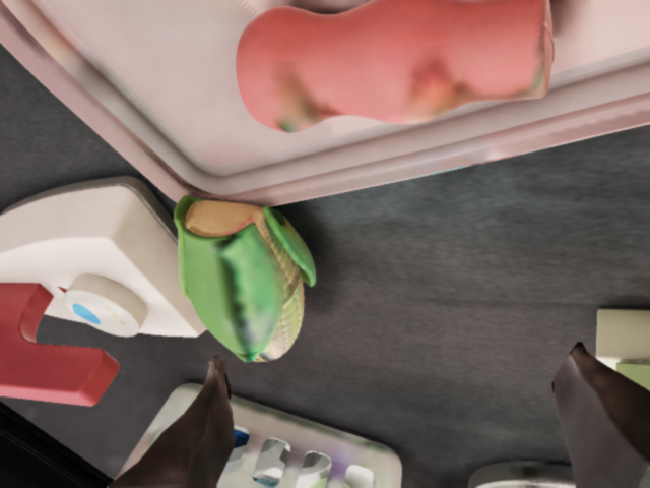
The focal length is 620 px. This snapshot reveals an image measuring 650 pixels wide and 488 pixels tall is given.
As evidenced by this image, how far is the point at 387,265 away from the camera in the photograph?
0.759 feet

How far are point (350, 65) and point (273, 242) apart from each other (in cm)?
8.7

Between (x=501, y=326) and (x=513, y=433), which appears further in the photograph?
(x=513, y=433)

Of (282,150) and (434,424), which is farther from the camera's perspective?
(434,424)

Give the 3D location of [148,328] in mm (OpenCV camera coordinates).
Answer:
(-79, 38, 277)

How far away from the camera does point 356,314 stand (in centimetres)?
26.5

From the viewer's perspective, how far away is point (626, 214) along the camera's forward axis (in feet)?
0.584

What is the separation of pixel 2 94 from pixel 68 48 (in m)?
0.053

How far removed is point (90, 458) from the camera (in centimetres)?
64.8

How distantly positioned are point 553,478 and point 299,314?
178mm

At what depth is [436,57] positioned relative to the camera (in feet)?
0.411

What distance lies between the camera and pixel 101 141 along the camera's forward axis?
223 mm

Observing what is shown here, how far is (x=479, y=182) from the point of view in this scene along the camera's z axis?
0.607ft

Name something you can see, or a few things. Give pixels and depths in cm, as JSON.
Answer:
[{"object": "red wavy toy", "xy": [441, 37], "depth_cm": 12.5}]

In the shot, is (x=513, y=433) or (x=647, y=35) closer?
(x=647, y=35)

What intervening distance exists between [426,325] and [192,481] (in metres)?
0.179

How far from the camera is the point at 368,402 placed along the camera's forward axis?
1.090 feet

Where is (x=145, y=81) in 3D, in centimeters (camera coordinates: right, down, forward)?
(-5.4, -4.9, 18.8)
